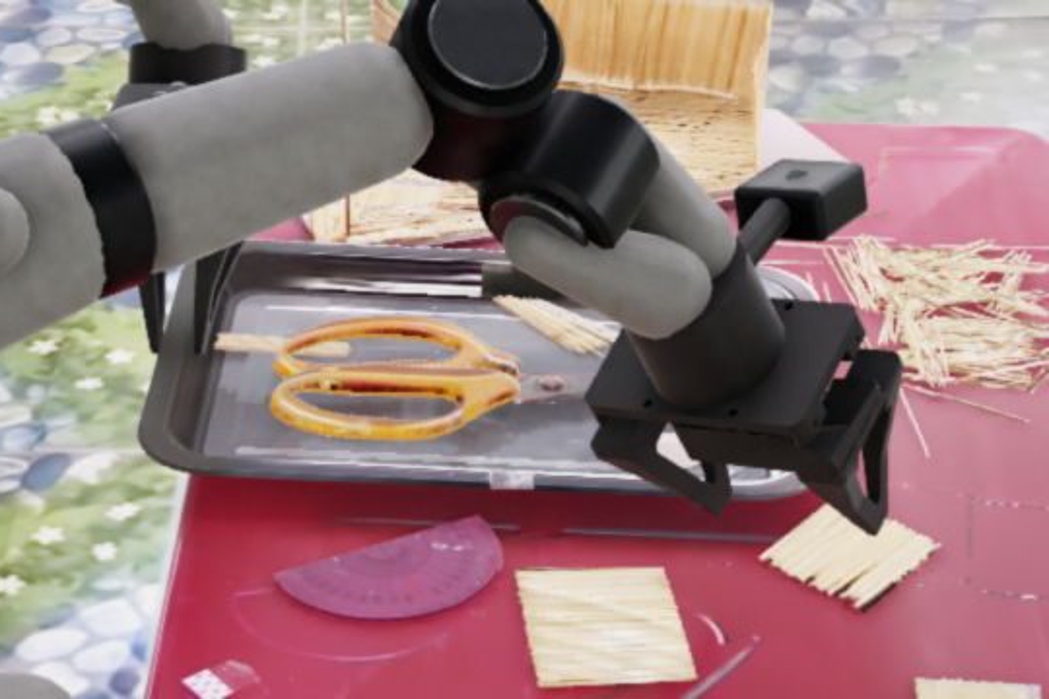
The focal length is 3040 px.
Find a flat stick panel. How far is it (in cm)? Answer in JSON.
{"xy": [640, 637], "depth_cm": 127.9}
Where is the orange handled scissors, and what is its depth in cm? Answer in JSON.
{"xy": [288, 408], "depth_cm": 140.1}
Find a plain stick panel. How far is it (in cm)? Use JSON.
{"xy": [896, 552], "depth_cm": 133.4}
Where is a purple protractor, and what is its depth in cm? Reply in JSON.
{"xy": [449, 567], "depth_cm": 132.2}
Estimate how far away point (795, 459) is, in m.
1.197
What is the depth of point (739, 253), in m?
1.191
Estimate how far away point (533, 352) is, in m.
1.478
